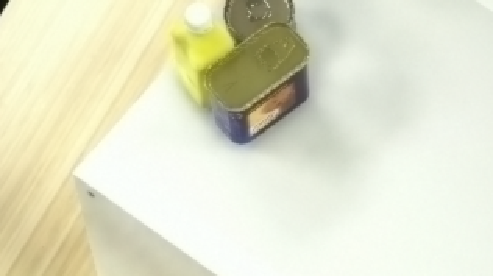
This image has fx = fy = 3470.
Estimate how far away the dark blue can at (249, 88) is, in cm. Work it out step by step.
Real size: about 11.3 cm
Opposite edges: (213, 116), (308, 45)
Apparent size = sqrt((308 - 213)^2 + (116 - 45)^2) = 119 px
Distance = focal length * real size / apparent size = 3470 * 11.3 / 119 = 329.5 cm
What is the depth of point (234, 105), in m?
3.205
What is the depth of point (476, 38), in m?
3.293
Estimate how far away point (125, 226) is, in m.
3.302
